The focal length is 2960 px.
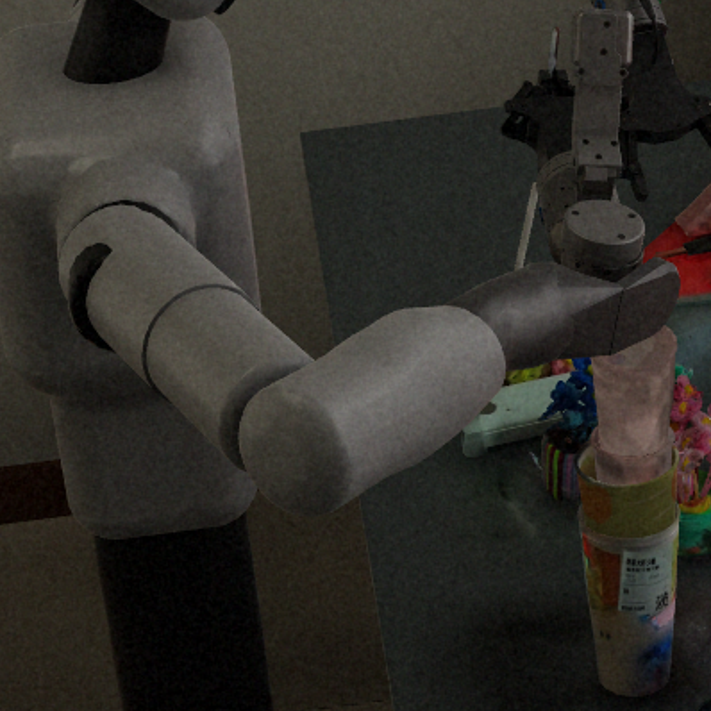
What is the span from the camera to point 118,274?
202.0cm

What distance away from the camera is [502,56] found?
3.958 metres

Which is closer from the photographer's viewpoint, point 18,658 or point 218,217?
point 218,217

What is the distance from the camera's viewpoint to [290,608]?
156.52 inches

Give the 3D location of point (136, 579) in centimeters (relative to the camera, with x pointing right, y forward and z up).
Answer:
(-17.9, 242.8, -18.3)

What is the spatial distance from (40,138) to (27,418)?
6.638ft

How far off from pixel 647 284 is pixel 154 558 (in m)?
0.563

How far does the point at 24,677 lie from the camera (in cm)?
389.9

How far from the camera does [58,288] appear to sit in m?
2.205

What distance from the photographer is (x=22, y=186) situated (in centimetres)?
216.4

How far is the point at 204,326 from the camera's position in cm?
192.4

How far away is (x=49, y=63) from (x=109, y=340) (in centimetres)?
33.1

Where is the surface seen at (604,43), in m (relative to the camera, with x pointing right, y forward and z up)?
(0.179, 2.113, 0.223)

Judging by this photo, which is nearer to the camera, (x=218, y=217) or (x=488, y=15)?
(x=218, y=217)

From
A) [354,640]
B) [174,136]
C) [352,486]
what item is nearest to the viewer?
[352,486]

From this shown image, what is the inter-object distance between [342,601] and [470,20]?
796 millimetres

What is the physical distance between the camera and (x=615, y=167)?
210.9 centimetres
